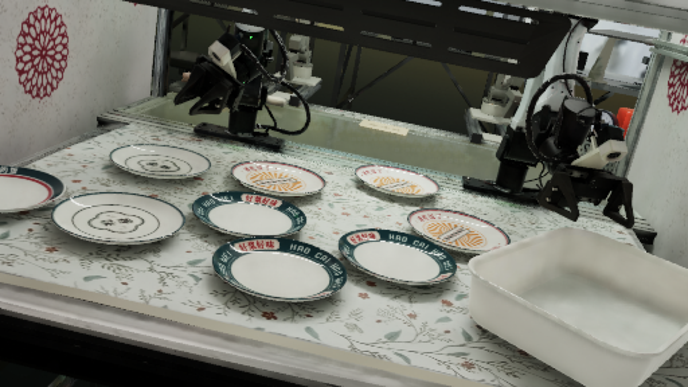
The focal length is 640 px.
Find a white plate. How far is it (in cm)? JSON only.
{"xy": [122, 156], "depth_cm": 116.5}
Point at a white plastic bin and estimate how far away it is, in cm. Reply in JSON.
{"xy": [591, 324], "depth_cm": 87.1}
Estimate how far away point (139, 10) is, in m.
1.531
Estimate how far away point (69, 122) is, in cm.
131.1
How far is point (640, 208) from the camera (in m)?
1.461
